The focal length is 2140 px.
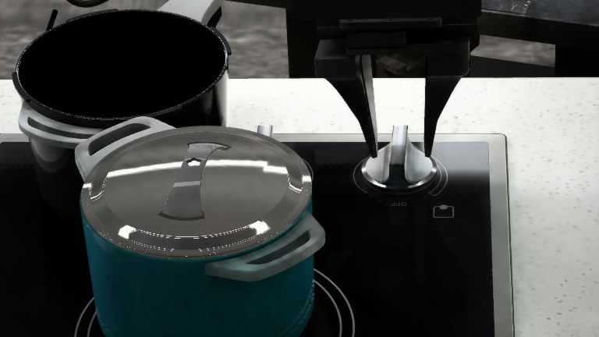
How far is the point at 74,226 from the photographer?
1.161 meters

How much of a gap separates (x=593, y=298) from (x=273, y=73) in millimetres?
1907

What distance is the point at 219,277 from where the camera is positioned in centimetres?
100.1

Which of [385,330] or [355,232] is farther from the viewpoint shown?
[355,232]

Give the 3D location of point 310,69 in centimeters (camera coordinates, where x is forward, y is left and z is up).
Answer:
(169.7, -0.8, 7.9)

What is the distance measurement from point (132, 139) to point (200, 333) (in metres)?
0.119

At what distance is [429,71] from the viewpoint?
1061 mm

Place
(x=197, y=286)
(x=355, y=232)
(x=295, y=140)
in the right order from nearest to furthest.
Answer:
(x=197, y=286)
(x=355, y=232)
(x=295, y=140)

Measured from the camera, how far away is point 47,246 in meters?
1.146

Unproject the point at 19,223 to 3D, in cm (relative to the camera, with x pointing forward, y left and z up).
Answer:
(116.5, 15.2, -3.0)

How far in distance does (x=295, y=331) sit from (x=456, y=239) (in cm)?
13.0

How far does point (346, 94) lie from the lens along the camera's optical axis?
3.654 ft

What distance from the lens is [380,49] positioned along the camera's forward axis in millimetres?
1059

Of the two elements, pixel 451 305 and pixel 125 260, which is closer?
pixel 125 260

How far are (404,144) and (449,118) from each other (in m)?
0.075

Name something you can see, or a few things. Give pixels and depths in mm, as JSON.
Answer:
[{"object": "teal pot", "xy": [126, 289], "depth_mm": 1017}, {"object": "stove knob", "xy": [398, 171], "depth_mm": 1164}, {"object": "pot lid", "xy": [164, 187], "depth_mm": 1030}]

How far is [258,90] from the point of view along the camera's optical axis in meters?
1.279

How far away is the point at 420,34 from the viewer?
1.063m
